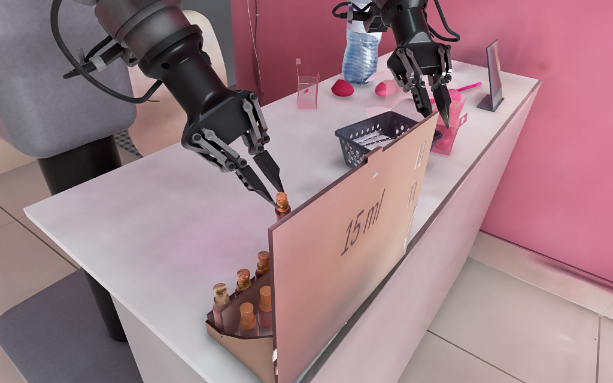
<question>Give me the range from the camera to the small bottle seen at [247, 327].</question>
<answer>~35.3 cm.</answer>
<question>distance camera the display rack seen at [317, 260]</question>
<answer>~28.9 cm.</answer>
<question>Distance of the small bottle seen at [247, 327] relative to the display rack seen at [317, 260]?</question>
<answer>~11.6 cm.</answer>
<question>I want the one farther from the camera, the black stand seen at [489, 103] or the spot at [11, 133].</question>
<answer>The black stand seen at [489, 103].</answer>
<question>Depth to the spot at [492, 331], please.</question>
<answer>~130.6 cm.</answer>
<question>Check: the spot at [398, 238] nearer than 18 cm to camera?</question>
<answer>No.</answer>
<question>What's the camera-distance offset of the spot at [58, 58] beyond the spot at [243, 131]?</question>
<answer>~13.6 cm.</answer>
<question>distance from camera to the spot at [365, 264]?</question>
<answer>~38.3 cm.</answer>
